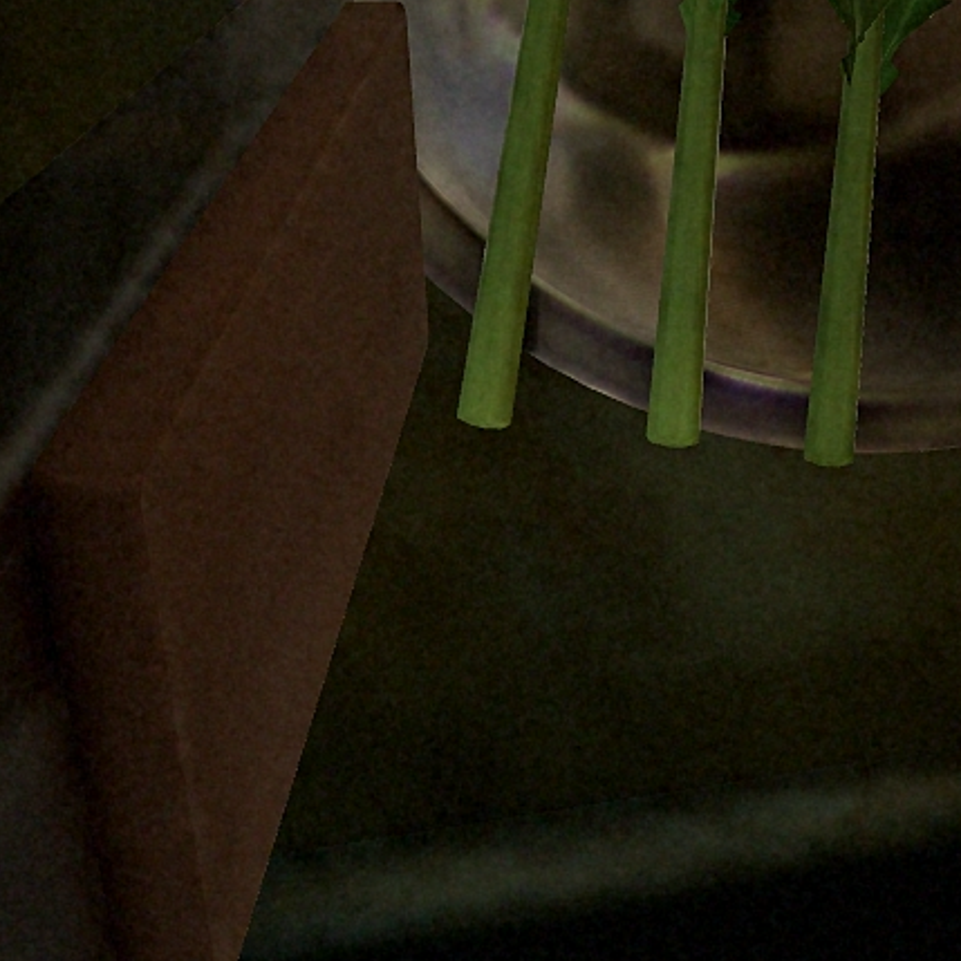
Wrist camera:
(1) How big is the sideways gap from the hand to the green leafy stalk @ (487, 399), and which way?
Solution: Close to 3.0 cm to the left.
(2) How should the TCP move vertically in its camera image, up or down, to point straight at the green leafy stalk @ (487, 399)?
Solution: That's a move down.
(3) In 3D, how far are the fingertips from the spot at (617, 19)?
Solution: I estimate 28.2 cm.
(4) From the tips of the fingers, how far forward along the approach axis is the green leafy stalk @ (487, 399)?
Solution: Approximately 15.3 cm.
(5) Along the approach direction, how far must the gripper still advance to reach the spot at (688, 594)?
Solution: The spot at (688, 594) is 24.6 cm ahead.
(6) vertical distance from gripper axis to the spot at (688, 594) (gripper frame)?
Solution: I'd say 18.3 cm down.
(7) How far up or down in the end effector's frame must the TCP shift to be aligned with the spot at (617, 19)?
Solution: Move the gripper 6.2 cm down.
